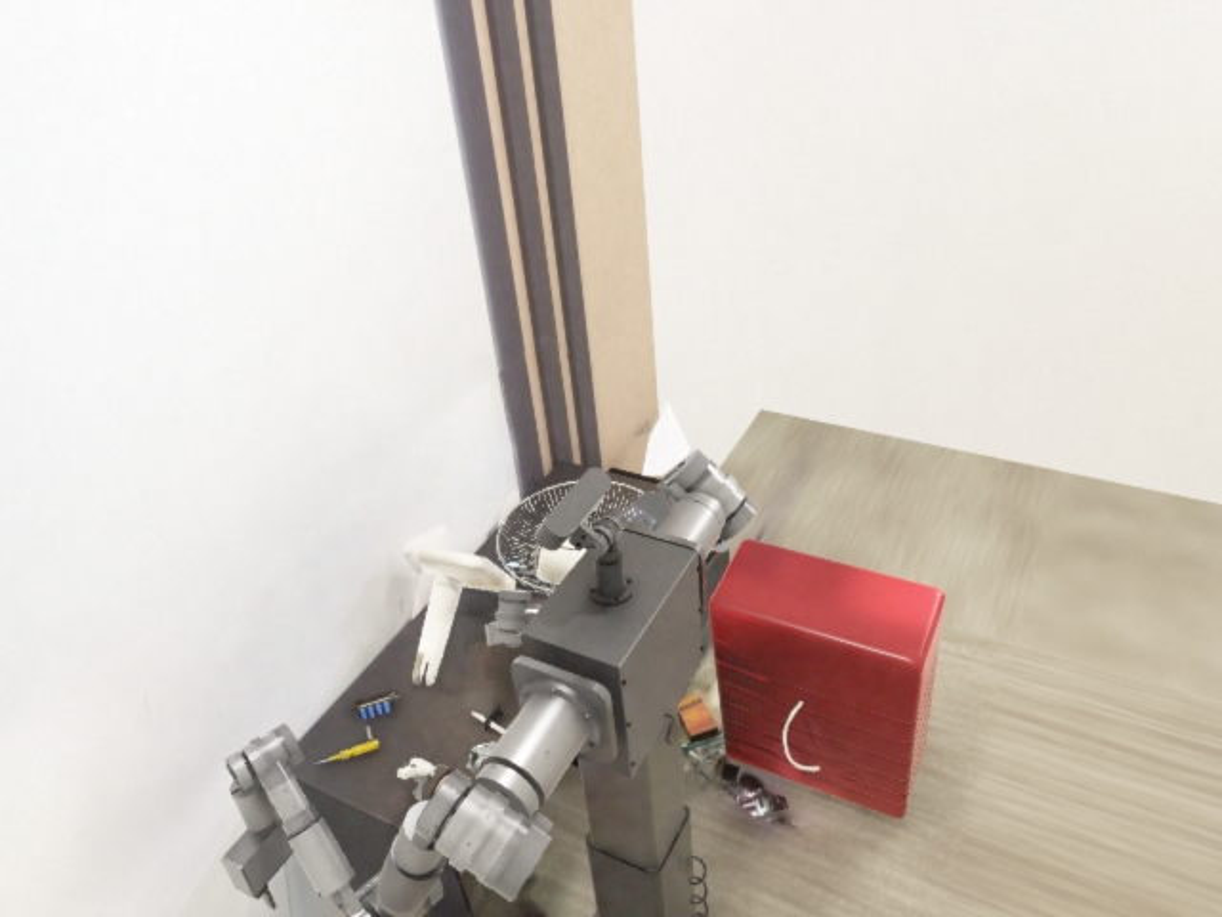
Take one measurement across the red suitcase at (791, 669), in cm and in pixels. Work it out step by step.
Real span ≈ 53.8 cm
Endpoints: (714, 650), (930, 706)
Span in pixels = √((930 - 714)² + (706 - 650)²) = 223 px
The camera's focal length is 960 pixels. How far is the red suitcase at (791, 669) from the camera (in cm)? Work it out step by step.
Depth = focal length × real span / span in pixels = 960 × 53.8 / 223 = 231.6 cm
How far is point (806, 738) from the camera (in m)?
2.52
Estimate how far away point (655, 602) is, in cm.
146.6
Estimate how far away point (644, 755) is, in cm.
153.9
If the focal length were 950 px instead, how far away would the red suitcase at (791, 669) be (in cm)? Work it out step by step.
Depth = focal length × real span / span in pixels = 950 × 53.8 / 223 = 229.2 cm
